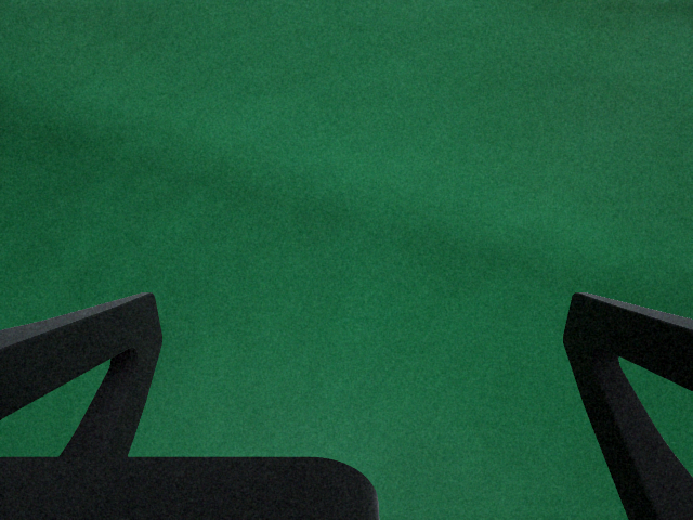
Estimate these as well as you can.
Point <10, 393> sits 73 millimetres from the camera.
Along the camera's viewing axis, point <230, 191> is 726 millimetres out.
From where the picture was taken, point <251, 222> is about 707 millimetres away.
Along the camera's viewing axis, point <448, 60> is 945 millimetres out.
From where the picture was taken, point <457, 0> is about 1038 millimetres away.
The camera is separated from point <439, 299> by 700 millimetres.
